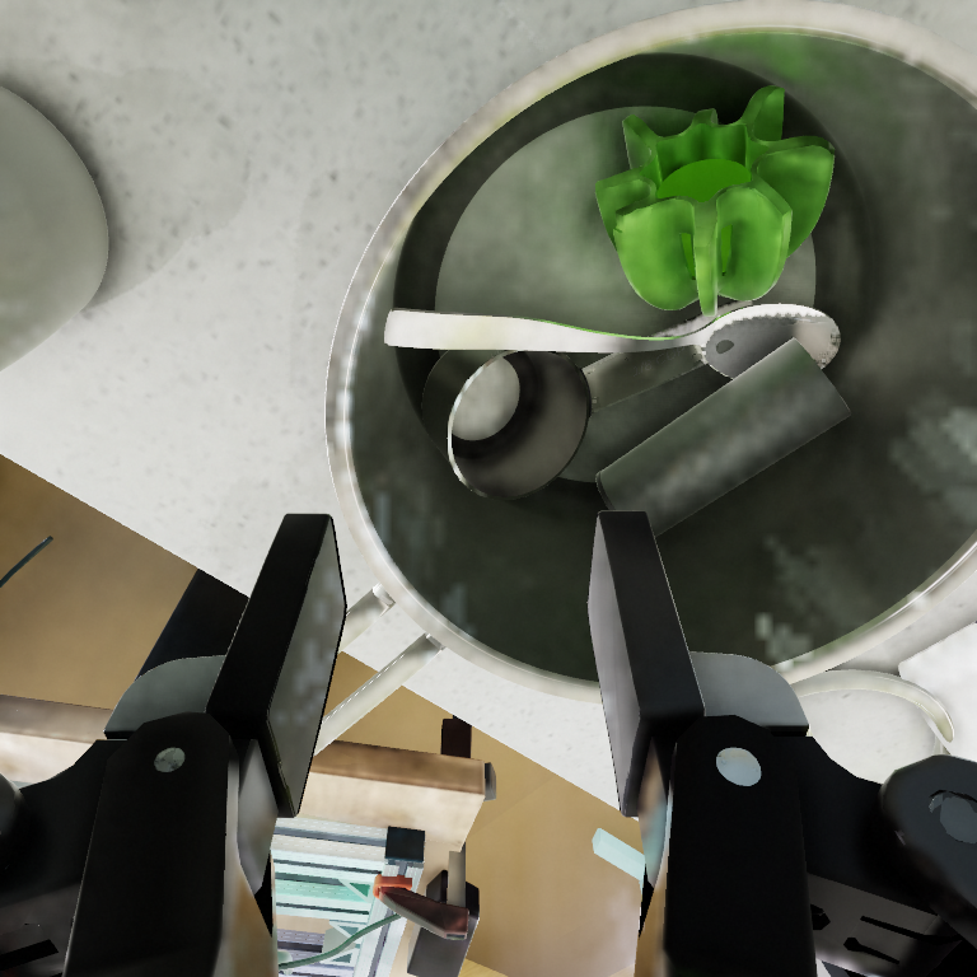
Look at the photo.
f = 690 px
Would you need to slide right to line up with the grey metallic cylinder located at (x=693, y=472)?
yes
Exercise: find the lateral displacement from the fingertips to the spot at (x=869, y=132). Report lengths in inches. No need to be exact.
Roughly 4 in right for the spot at (x=869, y=132).
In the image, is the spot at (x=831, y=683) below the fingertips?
Yes.
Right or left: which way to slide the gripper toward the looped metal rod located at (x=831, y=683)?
The looped metal rod located at (x=831, y=683)? right.
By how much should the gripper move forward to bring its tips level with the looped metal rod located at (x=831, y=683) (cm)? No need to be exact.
The looped metal rod located at (x=831, y=683) is 13 cm ahead.
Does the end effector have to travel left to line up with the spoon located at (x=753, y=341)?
no
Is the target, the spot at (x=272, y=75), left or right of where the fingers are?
Left!
